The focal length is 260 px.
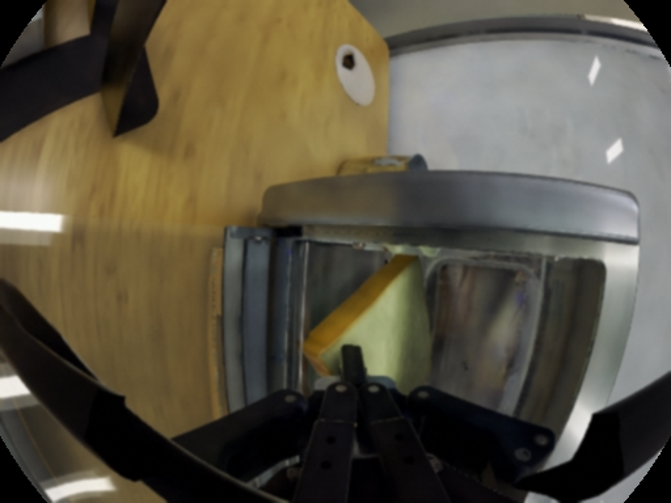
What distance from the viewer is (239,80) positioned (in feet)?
0.57

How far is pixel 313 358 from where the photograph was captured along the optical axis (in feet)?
0.41

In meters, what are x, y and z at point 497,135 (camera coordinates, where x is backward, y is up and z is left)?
(-0.314, 0.172, -0.240)

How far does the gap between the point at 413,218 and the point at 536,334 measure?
0.426 feet

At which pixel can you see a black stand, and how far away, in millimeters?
(136, 98), 116 millimeters

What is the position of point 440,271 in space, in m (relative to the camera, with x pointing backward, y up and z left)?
(-0.298, -0.024, -0.126)

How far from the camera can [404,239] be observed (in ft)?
0.31

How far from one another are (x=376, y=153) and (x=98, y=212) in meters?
0.33

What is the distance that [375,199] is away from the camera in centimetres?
9.4

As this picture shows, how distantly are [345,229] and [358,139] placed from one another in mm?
245

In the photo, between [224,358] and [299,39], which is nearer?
[224,358]

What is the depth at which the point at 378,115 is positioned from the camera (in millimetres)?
347

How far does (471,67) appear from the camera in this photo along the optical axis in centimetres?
32.4

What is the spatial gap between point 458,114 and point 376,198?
368mm

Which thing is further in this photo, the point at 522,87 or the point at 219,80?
the point at 522,87

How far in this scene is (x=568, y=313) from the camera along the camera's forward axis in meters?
0.12

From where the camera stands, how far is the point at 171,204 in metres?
0.15

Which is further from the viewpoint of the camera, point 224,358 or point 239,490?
point 224,358
